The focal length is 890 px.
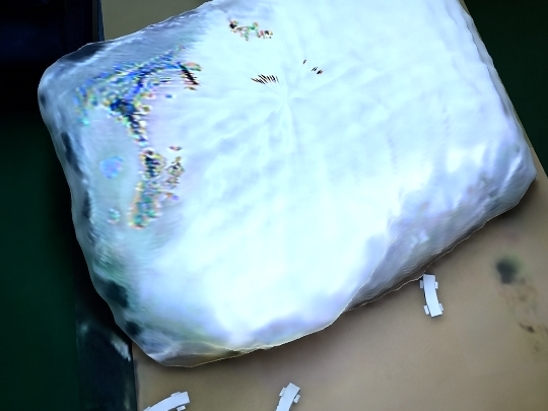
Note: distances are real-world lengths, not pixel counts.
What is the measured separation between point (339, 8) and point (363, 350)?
295mm

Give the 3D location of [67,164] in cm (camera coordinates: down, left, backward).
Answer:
(-3.1, 15.7, -67.9)

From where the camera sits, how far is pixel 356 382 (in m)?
0.691

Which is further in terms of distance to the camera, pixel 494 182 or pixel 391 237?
pixel 494 182

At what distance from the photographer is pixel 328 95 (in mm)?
715

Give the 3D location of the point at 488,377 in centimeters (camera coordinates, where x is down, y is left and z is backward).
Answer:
(13.4, -16.8, -69.1)

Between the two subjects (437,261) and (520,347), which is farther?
(437,261)

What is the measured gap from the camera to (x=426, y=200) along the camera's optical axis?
720 mm

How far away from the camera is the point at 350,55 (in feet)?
2.426

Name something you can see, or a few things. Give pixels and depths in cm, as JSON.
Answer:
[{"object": "white strip", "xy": [435, 309], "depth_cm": 72.3}]

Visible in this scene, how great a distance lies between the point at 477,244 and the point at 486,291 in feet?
0.158

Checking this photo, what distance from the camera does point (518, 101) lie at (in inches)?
74.42

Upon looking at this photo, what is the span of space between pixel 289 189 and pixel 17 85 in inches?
12.69

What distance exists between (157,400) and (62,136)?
0.215 m

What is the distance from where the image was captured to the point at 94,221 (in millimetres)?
654

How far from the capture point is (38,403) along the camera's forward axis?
71.0cm

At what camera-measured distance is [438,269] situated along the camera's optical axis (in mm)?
752

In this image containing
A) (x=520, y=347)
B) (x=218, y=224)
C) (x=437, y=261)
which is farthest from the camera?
(x=437, y=261)
